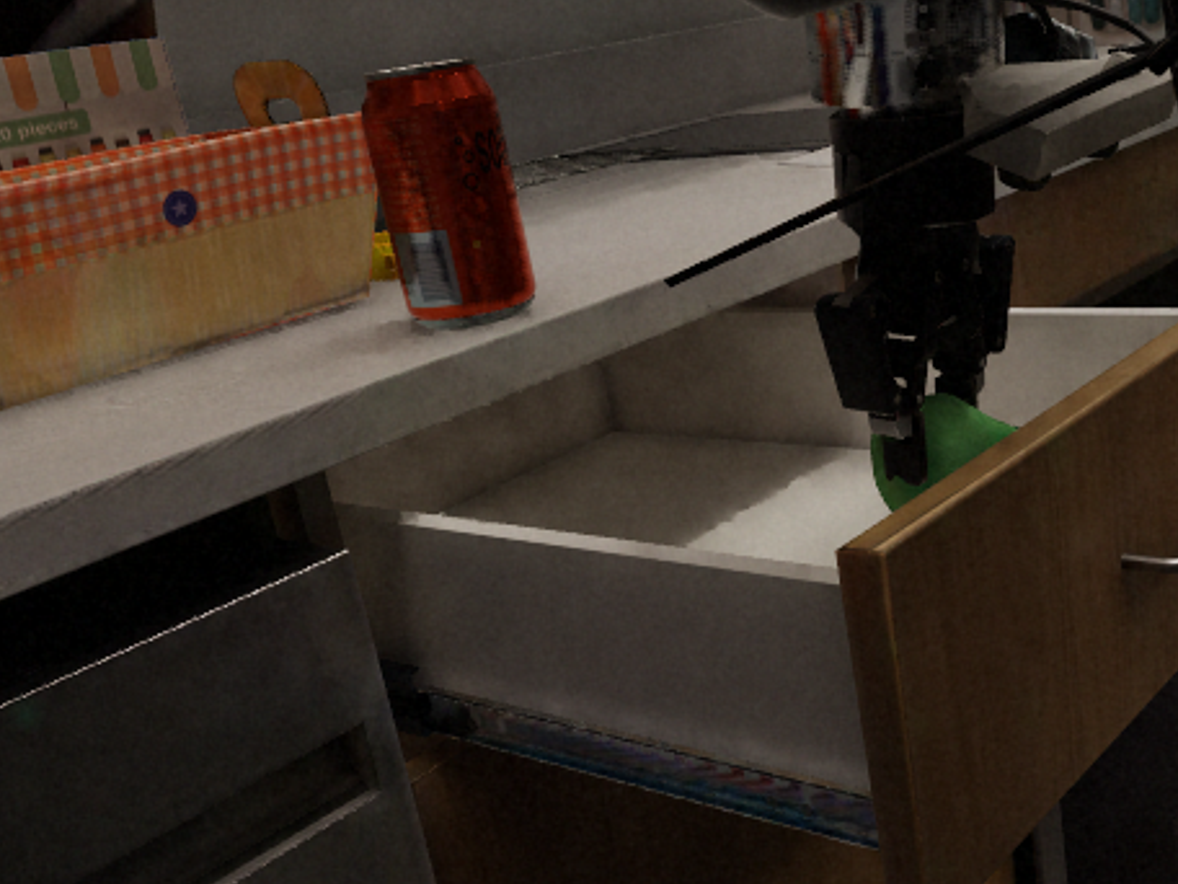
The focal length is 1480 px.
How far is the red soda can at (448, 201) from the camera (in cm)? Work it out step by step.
True span ~ 12.2 cm
Endpoints: (419, 64), (475, 325)
Apparent span = sqrt((475 - 419)**2 + (325 - 64)**2) = 267 px
Depth = focal length * true span / apparent span = 1480 * 12.2 / 267 = 67.6 cm
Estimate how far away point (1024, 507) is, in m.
0.550
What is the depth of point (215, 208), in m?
0.749
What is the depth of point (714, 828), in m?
0.892
